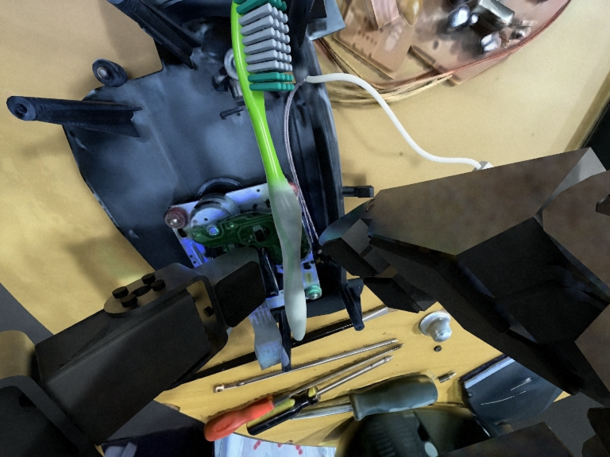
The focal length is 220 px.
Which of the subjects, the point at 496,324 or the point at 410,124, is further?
the point at 410,124

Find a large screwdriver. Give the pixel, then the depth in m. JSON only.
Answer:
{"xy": [425, 390], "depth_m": 0.261}

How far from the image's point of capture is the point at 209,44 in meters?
0.101

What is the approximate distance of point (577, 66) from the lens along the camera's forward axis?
0.451 feet

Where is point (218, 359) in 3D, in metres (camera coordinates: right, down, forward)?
(-0.084, 0.127, 0.211)

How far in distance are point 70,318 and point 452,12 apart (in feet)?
1.015

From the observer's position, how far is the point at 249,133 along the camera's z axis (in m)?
0.119

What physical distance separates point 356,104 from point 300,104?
39 mm

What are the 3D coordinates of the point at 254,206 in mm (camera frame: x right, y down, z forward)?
(-28, -12, 121)

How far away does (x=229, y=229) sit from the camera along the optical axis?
4.21 inches

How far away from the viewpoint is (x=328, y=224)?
0.142m

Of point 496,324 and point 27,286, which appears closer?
point 496,324

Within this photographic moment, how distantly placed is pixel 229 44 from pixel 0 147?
0.128 meters

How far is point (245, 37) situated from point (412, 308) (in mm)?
115

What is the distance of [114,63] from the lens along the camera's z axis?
9.5 cm

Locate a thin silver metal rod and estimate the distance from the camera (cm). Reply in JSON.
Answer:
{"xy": [337, 356], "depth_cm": 23.3}

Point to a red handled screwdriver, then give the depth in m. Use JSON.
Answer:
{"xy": [231, 423], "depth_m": 0.239}

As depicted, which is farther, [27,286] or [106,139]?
[27,286]

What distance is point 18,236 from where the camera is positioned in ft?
0.433

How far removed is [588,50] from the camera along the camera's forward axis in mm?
134
